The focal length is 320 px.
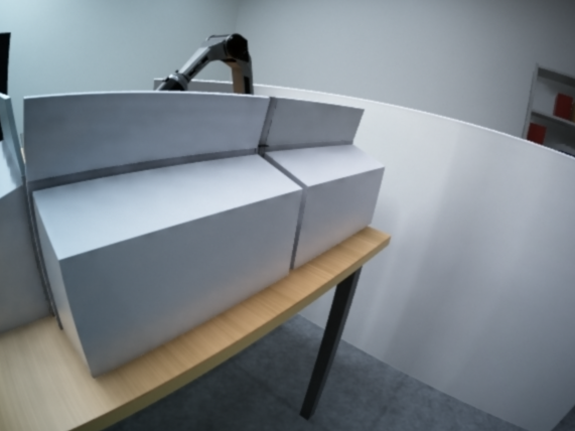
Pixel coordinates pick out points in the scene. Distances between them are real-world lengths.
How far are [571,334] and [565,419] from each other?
2.030ft

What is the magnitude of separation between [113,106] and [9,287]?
24.6 centimetres

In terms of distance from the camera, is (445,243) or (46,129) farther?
(445,243)

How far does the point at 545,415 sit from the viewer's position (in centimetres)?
82.7

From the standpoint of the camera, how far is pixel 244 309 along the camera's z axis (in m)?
0.428

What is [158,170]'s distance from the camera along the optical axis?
0.365m

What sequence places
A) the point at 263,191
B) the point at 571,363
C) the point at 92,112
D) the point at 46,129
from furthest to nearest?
the point at 571,363 > the point at 263,191 > the point at 92,112 > the point at 46,129

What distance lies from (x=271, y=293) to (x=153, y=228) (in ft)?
0.775

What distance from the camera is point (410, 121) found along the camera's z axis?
1.022 m

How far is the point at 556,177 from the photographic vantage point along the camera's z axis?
746 millimetres

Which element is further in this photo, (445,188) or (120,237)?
(445,188)

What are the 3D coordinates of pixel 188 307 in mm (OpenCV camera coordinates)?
(-115, 108, 357)

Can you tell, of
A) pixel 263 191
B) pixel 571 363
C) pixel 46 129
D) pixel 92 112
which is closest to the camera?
pixel 46 129

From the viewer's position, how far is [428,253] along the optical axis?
42.56 inches

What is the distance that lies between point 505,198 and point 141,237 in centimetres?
102.4

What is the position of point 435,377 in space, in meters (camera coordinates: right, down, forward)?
(0.620, 0.676, 1.139)

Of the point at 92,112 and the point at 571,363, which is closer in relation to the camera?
the point at 92,112

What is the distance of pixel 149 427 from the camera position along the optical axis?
0.843 m

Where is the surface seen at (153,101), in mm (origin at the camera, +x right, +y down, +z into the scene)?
(-147, -125, 319)

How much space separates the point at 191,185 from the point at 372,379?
1.190m

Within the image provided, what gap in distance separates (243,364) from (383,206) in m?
0.827

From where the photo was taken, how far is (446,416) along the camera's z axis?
1005mm

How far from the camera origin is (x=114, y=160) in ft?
1.039
